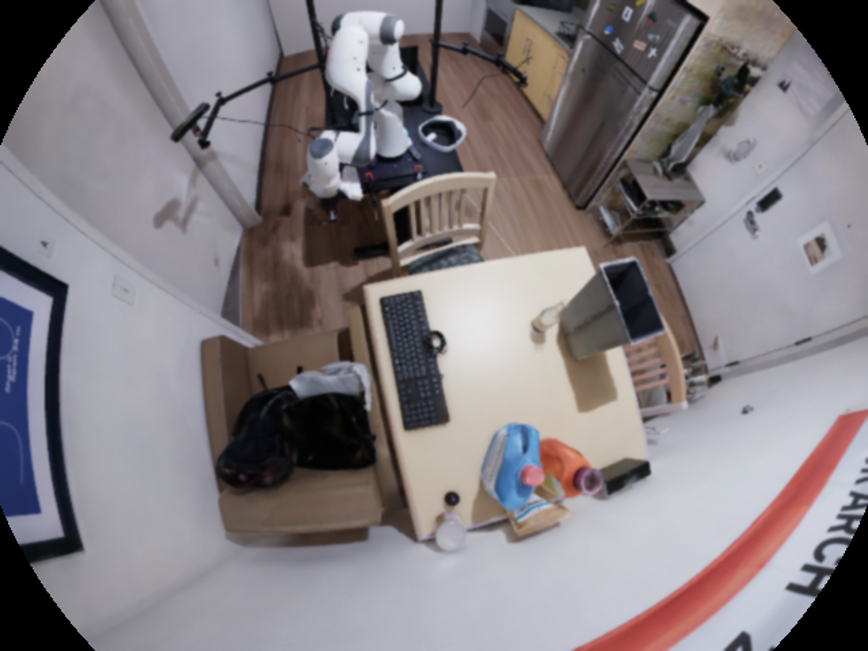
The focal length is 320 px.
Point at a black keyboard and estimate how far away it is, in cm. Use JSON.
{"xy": [419, 357], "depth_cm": 102.7}
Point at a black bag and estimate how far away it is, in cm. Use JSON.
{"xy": [345, 440], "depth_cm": 93.7}
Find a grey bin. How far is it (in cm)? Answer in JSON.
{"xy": [610, 307], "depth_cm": 79.0}
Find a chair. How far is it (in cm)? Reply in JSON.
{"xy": [678, 393], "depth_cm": 96.4}
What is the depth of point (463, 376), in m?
1.038
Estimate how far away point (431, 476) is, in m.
0.942
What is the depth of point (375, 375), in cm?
110.3
